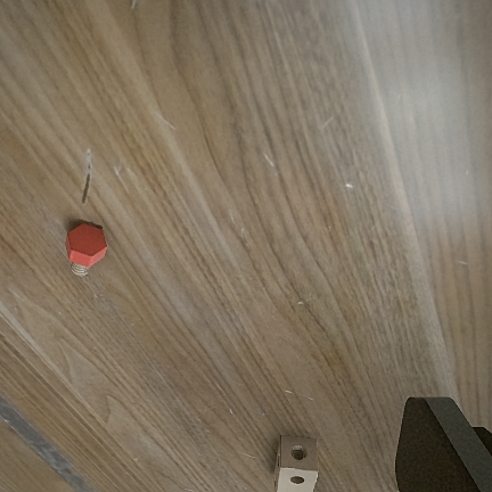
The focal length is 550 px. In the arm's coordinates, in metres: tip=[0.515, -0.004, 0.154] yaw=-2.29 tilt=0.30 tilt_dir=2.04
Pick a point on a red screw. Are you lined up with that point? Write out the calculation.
Red screw: pixel (82, 242)
Going straight down, the gripper lands at: (237, 60)
Gap right in the image ≈ -0.088 m
Gap up in the image ≈ -0.108 m
Image right, in the arm's axes = (cos(yaw), sin(yaw)) = (cos(-2.29), sin(-2.29)) = (-0.659, -0.752)
Image up, in the arm's axes = (-sin(yaw), cos(yaw)) = (0.752, -0.659)
Move = gap right × image right + gap up × image up = -0.088 × (-0.659, -0.752) + (-0.108) × (0.752, -0.659) = (-0.023, 0.137) m
New position = tip + move = (0.515, -0.004) + (-0.023, 0.137) = (0.492, 0.133) m
Distance to move = √((-0.023)² + 0.137²) = 0.139 m
Lined up (within 0.02 m)? 0.139 ≥ 0.02, so no
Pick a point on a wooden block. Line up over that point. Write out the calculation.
Wooden block: pixel (294, 474)
Going straight down, the gripper lands at: (237, 60)
Gap right in the image ≈ 0.061 m
Gap up in the image ≈ -0.317 m
Image right, in the arm's axes = (cos(yaw), sin(yaw)) = (cos(-2.29), sin(-2.29)) = (-0.659, -0.752)
Image up, in the arm's axes = (-sin(yaw), cos(yaw)) = (0.752, -0.659)
Move = gap right × image right + gap up × image up = 0.061 × (-0.659, -0.752) + (-0.317) × (0.752, -0.659) = (-0.279, 0.163) m
New position = tip + move = (0.515, -0.004) + (-0.279, 0.163) = (0.236, 0.159) m
Distance to move = √((-0.279)² + 0.163²) = 0.323 m
Lined up before moving (within 0.02 m)? 0.323 ≥ 0.02, so no
